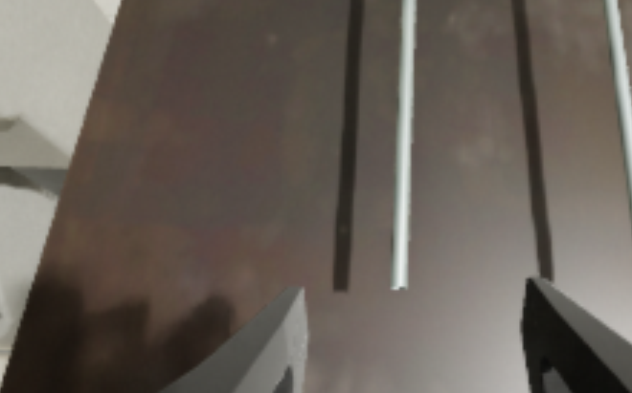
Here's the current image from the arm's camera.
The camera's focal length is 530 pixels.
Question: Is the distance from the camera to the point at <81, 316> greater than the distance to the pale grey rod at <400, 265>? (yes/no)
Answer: Yes

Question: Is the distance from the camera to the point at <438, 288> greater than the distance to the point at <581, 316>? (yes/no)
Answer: Yes

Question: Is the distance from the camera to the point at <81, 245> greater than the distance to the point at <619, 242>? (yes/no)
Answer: Yes

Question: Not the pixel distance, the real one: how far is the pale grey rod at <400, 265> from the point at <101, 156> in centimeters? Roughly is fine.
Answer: The 3D distance between the pale grey rod at <400, 265> and the point at <101, 156> comes to 24 cm.

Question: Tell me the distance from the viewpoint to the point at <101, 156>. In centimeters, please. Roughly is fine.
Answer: The scene depth at the point at <101, 156> is 40 cm.

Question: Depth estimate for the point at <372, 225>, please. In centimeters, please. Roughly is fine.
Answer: The range from the camera to the point at <372, 225> is 35 cm.

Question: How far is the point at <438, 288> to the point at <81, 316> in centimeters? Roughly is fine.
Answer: The distance of the point at <438, 288> from the point at <81, 316> is about 22 cm.

